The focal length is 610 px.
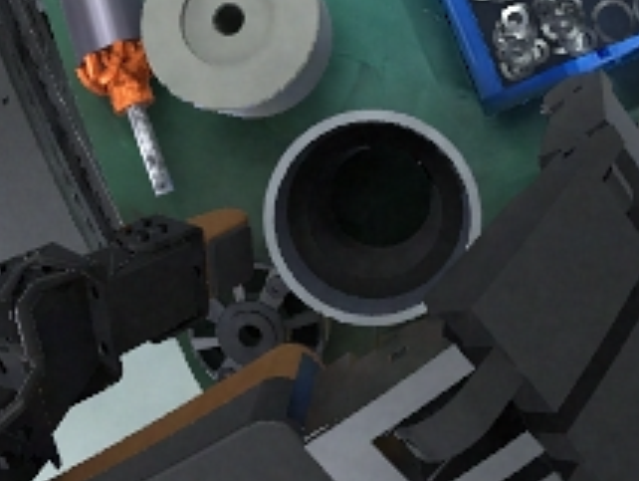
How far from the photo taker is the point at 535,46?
292 millimetres

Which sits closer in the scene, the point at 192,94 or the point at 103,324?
the point at 103,324

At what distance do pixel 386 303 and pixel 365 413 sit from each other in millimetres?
134

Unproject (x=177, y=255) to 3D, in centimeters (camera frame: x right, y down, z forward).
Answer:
(-4.5, 0.5, 19.3)

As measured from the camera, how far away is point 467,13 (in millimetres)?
275

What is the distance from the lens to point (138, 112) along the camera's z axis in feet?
0.99

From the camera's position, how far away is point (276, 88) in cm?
26.3

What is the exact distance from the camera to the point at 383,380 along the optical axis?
9.2 centimetres

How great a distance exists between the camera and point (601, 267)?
104 millimetres

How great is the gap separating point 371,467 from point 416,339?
22mm

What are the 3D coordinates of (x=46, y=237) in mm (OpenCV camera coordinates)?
(-262, 5, 551)

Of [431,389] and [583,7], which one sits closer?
[431,389]

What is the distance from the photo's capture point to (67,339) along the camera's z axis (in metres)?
0.16

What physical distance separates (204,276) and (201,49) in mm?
118

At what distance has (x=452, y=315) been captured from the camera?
0.10 m

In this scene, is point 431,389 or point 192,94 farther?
point 192,94

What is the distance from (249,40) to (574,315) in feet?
0.69
